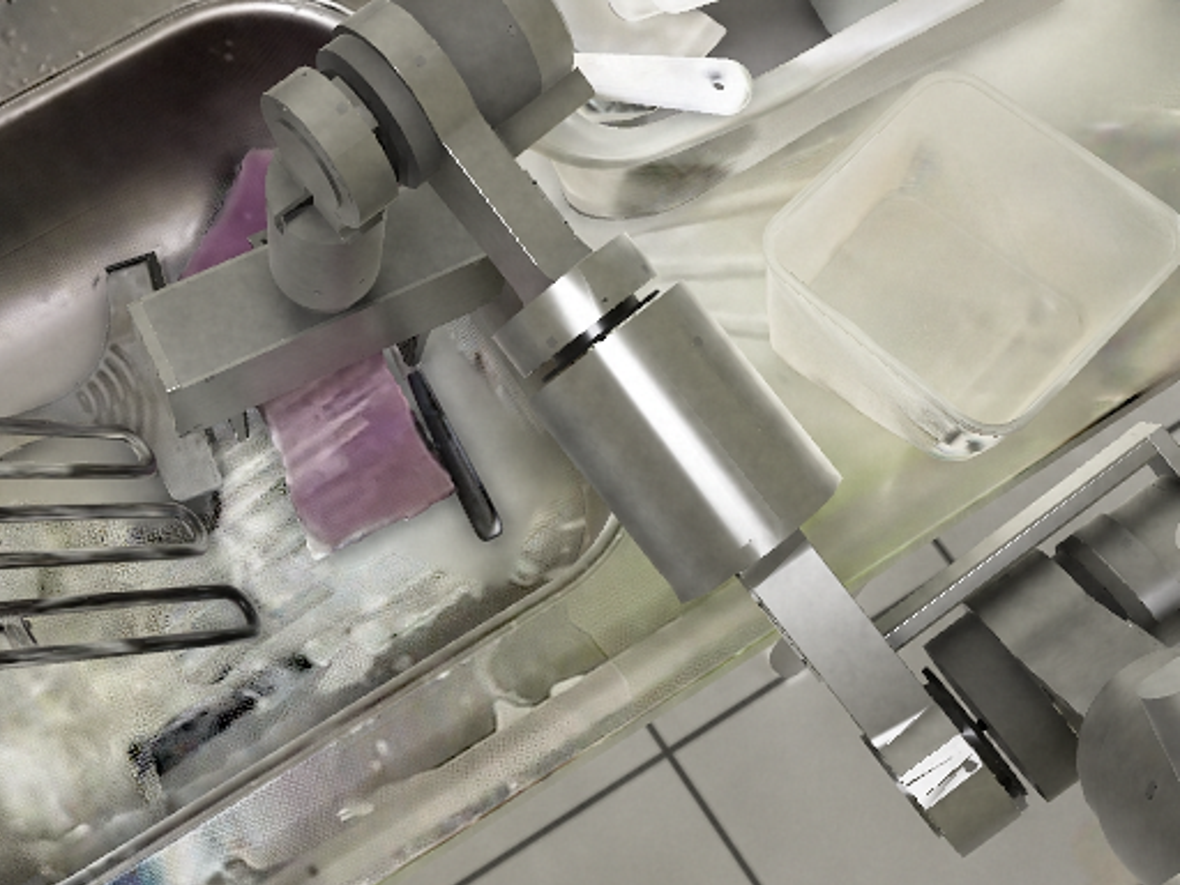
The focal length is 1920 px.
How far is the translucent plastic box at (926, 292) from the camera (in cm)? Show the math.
Actual size ~ 14.8 cm
Endpoints: (832, 393), (1071, 140)
Size in pixels = sqrt((1071 - 832)**2 + (393 - 140)**2) = 348 px
Depth = focal length * actual size / size in pixels = 1920 * 14.8 / 348 = 81.7 cm
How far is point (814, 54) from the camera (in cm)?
82.8
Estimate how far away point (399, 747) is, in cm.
83.0
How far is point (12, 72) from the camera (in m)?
0.944
